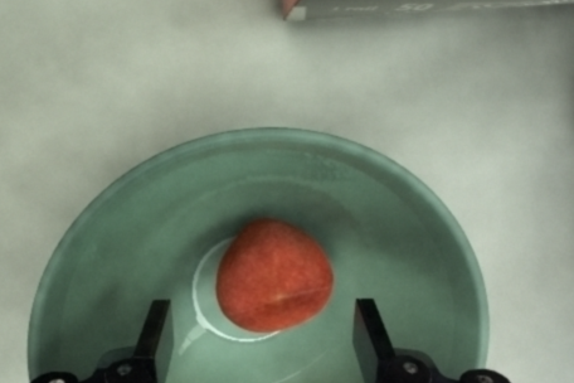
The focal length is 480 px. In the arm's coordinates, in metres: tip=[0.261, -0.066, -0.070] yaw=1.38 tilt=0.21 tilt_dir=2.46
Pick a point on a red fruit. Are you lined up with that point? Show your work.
Red fruit: pixel (273, 270)
Spot straight below the gripper: (263, 301)
Gap right in the image: about 0.005 m
Gap up in the image: about 0.013 m
Image right, in the arm's axes = (cos(yaw), sin(yaw)) = (cos(1.38), sin(1.38)) = (0.190, 0.982)
Image up, in the arm's axes = (-sin(yaw), cos(yaw)) = (-0.982, 0.190)
Move = gap right * image right + gap up * image up = 0.005 * (0.190, 0.982) + 0.013 * (-0.982, 0.190) = (-0.012, 0.007) m
New position = tip + move = (0.261, -0.066) + (-0.012, 0.007) = (0.249, -0.059) m
Length of the move = sqrt((-0.012)^2 + 0.007^2) = 0.014 m
Lined up (within 0.02 m)? 0.014 < 0.02, so yes
